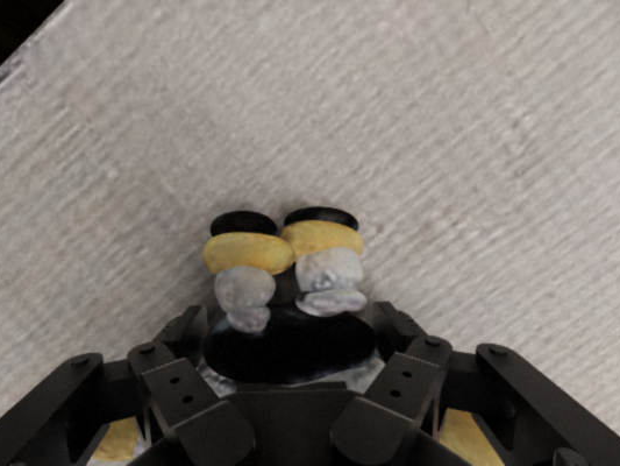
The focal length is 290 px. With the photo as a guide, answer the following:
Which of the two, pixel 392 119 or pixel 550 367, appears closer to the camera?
pixel 392 119

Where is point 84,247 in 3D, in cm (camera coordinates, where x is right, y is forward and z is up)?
(-12.3, 15.2, -0.8)

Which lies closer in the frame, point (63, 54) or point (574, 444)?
point (574, 444)

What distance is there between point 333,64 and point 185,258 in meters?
0.127

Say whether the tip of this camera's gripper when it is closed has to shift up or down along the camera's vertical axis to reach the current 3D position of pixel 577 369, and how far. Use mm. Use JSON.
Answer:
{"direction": "down", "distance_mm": 38}

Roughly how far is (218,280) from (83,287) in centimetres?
9.6

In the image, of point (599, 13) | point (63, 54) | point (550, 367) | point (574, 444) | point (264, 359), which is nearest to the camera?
point (574, 444)

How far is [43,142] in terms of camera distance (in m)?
0.144

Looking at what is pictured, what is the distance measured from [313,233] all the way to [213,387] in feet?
0.239

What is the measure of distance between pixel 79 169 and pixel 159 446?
0.145 meters

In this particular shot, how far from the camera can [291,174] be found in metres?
0.156

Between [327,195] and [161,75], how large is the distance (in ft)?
0.341

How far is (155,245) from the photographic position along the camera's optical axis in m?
0.155

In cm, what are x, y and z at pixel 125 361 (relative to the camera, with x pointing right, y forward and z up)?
(-6.4, 9.8, -4.5)

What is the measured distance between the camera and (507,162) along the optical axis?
0.542ft

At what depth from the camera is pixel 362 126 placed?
15.6 centimetres

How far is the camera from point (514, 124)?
16.2 cm

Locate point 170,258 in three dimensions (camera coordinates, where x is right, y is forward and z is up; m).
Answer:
(-0.077, 0.157, -0.014)

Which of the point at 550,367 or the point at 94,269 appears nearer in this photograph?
the point at 94,269

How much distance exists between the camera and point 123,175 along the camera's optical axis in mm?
148

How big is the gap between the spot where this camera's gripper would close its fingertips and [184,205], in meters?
0.081

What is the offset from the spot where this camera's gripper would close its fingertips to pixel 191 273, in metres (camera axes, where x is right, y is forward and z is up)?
(-0.055, 0.009, 0.021)

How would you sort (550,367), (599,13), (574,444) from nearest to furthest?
1. (574,444)
2. (599,13)
3. (550,367)

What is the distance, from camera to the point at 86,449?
81mm

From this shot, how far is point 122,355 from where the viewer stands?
0.163 m

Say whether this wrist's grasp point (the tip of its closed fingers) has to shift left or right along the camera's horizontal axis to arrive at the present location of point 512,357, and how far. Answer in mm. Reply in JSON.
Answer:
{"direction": "right", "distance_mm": 74}

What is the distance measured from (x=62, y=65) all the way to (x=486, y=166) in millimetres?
224
